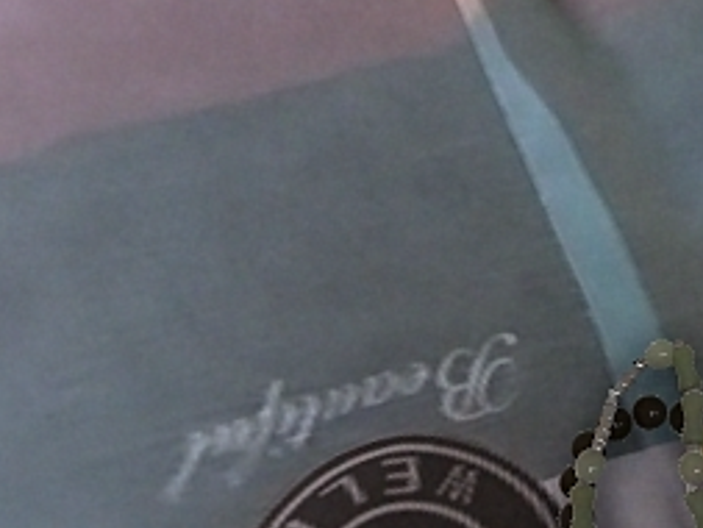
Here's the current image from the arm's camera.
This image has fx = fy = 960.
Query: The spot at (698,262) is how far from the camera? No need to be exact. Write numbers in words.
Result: twenty-six centimetres
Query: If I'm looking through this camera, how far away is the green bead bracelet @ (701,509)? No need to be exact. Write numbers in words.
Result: twenty-one centimetres
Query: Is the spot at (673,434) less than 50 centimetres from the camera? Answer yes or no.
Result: yes
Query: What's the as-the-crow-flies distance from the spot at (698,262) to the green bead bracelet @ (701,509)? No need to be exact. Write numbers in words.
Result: eight centimetres
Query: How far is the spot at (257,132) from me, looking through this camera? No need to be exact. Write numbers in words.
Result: thirty-two centimetres
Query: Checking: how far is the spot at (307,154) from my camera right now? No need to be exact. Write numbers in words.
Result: thirty-one centimetres
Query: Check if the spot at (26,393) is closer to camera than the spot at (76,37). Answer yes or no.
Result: yes
